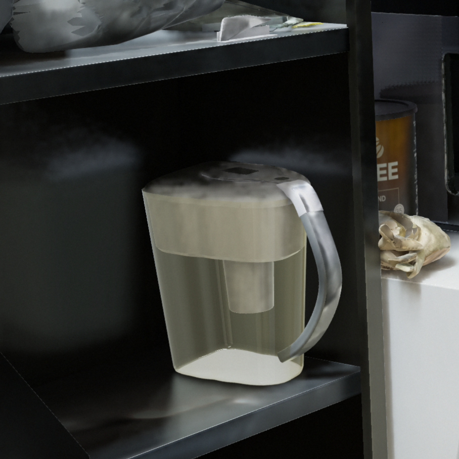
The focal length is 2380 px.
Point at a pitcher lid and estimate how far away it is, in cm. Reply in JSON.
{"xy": [236, 189], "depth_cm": 267.6}
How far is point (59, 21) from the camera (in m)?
2.415
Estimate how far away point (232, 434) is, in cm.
261.1
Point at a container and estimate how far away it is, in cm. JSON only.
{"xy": [217, 278], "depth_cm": 270.6}
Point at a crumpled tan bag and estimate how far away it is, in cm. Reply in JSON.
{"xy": [408, 250], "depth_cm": 273.4}
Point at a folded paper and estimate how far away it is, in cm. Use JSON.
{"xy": [228, 31], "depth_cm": 254.9}
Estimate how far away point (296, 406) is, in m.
2.685
